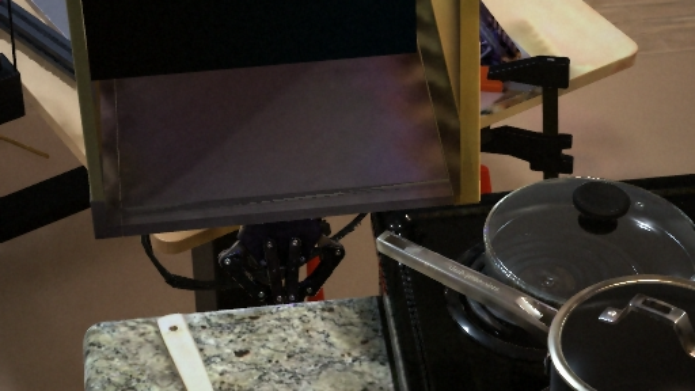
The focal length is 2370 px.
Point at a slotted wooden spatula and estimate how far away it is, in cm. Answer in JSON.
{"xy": [178, 344], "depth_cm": 222.8}
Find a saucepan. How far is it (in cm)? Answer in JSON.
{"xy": [489, 293], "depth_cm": 202.8}
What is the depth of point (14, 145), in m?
3.911
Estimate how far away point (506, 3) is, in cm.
277.6
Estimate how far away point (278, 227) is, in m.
2.346
